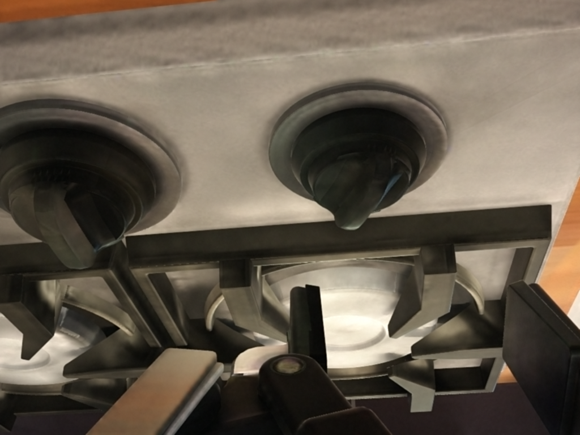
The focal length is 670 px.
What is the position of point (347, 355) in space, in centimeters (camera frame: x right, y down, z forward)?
(2.4, 5.9, 28.5)

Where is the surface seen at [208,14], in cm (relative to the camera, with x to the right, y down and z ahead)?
(-2.0, -4.9, 16.3)

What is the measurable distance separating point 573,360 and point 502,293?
0.130 m

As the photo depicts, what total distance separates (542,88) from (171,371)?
0.116 m

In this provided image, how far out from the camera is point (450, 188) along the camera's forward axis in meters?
0.203

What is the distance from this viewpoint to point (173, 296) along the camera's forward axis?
250 mm

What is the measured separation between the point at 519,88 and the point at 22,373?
240mm

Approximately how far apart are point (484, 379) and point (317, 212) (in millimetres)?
148

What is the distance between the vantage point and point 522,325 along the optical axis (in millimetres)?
156

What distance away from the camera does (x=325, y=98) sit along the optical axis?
0.167 meters

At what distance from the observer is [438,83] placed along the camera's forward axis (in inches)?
6.58

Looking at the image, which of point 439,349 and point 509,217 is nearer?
point 509,217

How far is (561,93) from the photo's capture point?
17.1 cm

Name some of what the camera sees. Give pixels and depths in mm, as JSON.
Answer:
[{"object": "stove knob", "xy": [355, 157], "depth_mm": 168}]

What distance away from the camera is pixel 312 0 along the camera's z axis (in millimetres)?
161

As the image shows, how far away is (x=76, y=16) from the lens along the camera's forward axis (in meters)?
0.166

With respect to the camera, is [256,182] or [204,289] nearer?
[256,182]

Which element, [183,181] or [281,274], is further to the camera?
[281,274]
